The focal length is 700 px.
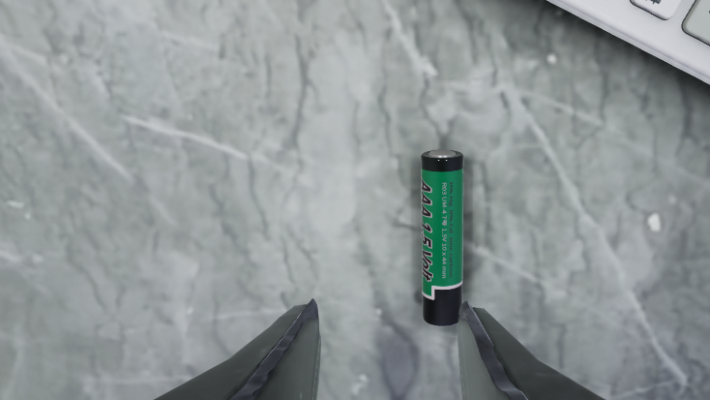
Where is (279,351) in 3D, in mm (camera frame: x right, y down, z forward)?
(-12, 24, 110)

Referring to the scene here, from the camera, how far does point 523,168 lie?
0.556ft

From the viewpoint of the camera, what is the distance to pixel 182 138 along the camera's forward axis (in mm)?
176

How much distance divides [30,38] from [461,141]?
0.351 ft

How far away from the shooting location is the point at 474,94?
0.166 metres

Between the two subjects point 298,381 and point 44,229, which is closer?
point 298,381

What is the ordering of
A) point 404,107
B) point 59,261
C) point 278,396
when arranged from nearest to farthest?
1. point 278,396
2. point 404,107
3. point 59,261

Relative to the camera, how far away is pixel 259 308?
188mm

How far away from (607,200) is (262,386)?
0.357 feet

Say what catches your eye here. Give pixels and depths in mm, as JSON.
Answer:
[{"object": "green battery", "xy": [444, 275], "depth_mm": 168}]

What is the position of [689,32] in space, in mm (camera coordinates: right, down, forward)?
(66, -33, 137)

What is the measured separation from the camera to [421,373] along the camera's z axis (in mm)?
188

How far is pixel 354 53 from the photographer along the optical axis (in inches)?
6.54

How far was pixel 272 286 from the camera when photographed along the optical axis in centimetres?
18.5

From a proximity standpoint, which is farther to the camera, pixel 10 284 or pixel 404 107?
pixel 10 284

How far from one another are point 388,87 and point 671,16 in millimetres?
64

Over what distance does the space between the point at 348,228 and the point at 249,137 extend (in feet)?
0.110

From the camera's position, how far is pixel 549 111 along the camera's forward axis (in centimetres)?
16.5
